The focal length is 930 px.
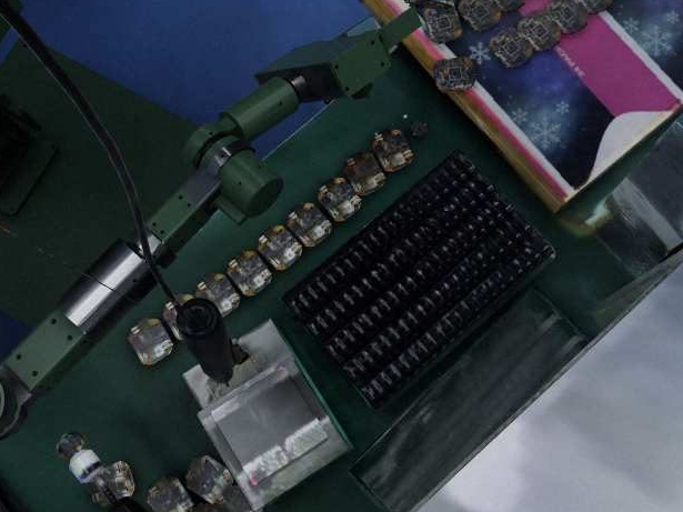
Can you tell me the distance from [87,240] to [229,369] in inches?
37.78

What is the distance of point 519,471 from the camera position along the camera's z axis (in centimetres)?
77.7

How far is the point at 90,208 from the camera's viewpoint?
188.3 centimetres

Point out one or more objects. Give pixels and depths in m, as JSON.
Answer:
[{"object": "silver screw feeder", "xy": [267, 347], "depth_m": 1.175}]

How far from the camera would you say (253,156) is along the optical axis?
3.071 ft

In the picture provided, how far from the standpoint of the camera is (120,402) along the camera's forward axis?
1256 millimetres

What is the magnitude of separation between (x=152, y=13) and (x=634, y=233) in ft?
4.64

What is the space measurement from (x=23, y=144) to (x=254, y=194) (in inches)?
43.25

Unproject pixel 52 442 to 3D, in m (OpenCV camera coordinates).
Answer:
(-0.380, 0.246, 1.250)

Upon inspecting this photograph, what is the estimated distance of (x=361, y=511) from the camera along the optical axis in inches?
47.82

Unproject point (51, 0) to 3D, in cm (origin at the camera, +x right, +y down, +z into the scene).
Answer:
(-69.5, -61.5, 225.1)

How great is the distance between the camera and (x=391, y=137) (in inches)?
50.90

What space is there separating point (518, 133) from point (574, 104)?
9.0 cm

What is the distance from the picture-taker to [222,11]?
2.23 m

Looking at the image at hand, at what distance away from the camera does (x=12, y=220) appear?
6.183 feet
